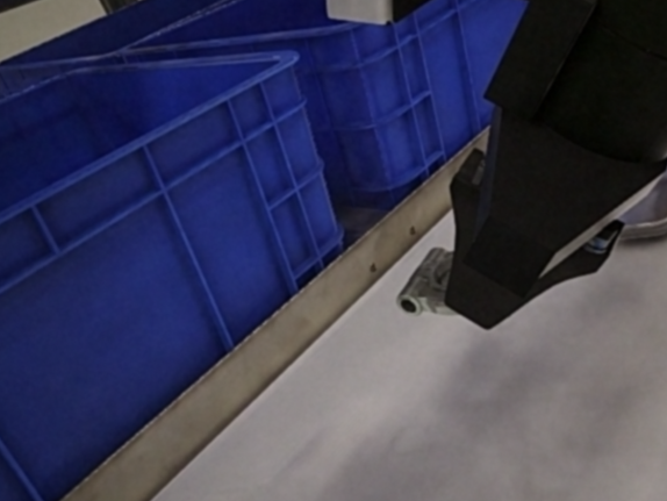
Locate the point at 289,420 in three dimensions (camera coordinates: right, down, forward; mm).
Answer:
(-26, 101, 407)

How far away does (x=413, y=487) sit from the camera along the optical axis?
0.318 m

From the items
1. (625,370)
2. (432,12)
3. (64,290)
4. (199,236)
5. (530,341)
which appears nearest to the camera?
(625,370)

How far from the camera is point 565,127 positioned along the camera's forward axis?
0.206m

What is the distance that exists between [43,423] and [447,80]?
42.0 centimetres

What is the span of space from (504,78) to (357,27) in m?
0.317

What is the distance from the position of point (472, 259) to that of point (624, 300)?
235 millimetres

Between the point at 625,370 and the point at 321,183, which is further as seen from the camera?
the point at 321,183

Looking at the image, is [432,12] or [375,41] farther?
[432,12]

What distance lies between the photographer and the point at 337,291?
50.0cm

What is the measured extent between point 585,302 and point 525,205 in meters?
0.237

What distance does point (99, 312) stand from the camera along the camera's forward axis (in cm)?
37.0

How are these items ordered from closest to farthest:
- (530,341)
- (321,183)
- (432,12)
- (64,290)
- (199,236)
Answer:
1. (64,290)
2. (530,341)
3. (199,236)
4. (321,183)
5. (432,12)

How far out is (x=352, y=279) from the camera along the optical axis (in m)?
0.511

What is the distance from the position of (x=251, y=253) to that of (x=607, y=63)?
11.57 inches

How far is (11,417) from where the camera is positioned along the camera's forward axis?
1.120 ft

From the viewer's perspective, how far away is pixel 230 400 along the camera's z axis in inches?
17.04

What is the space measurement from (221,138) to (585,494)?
0.906ft

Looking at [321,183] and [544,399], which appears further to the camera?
[321,183]

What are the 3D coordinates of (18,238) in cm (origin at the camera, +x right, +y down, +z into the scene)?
(-15.3, -0.6, 33.1)

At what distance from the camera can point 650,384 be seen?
1.037ft

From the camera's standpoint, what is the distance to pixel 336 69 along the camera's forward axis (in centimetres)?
51.3

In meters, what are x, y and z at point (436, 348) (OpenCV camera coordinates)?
(0.062, 0.059, 0.412)
